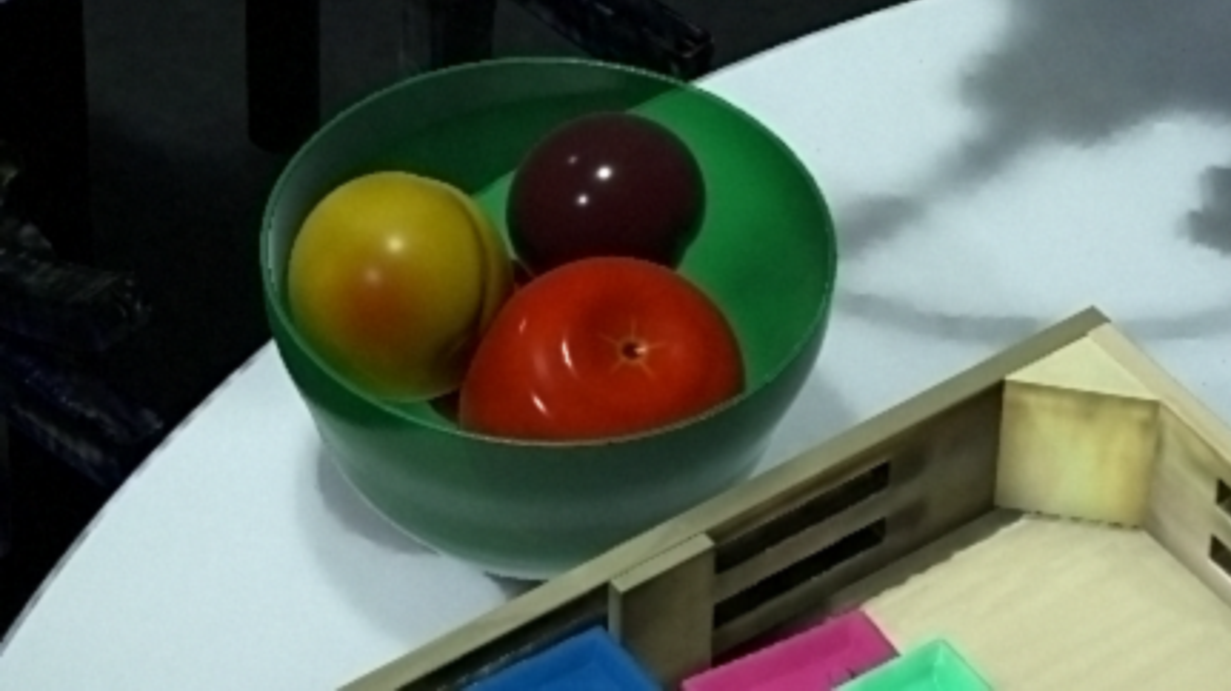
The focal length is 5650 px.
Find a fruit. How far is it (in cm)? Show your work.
Position in the image: (426, 249)
Opposite edges: (302, 228), (485, 332)
Span in the image = sqrt((485 - 302)^2 + (332 - 228)^2) = 210 px
Physical span ≈ 5.6 cm
Distance from the camera = focal length * physical span / span in the image = 5650 * 5.6 / 210 = 150.7 cm
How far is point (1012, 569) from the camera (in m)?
1.51
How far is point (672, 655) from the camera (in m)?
1.46
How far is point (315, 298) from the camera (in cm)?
147.4
